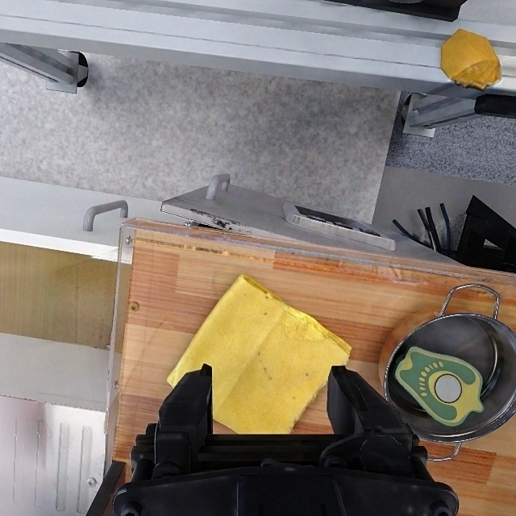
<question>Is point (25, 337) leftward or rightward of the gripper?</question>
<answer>Left.</answer>
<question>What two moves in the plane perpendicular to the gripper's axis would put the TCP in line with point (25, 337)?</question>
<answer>9.1 in left; 2.7 in down.</answer>
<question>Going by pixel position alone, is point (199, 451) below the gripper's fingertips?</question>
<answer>Yes.</answer>
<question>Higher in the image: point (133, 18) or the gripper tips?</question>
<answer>Point (133, 18).</answer>
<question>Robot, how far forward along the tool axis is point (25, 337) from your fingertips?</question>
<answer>8.6 in.</answer>
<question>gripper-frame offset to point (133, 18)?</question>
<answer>3.3 in left; 7.6 in up; 5.2 in forward.</answer>
